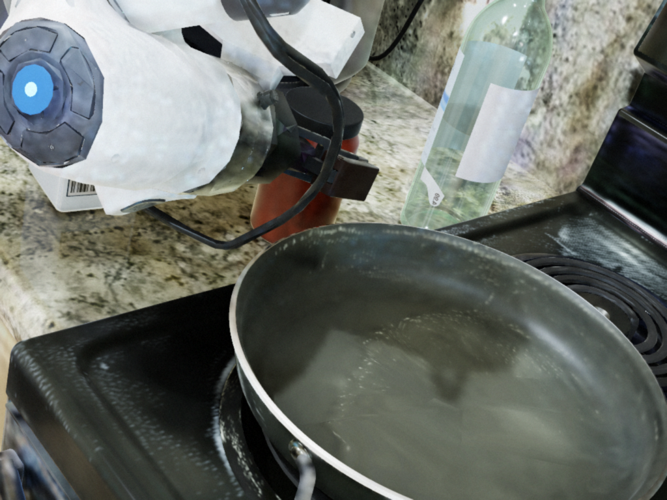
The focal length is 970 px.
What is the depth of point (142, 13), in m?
0.508
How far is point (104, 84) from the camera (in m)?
0.454
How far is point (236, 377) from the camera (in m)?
0.587
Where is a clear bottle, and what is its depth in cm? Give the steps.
Location: (474, 114)
Opposite edges: (441, 100), (522, 129)
Apparent size = sqrt((522 - 441)^2 + (129 - 100)^2) = 86 px
True size: about 7.4 cm
Depth = focal length * true size / apparent size = 970 * 7.4 / 86 = 83.5 cm
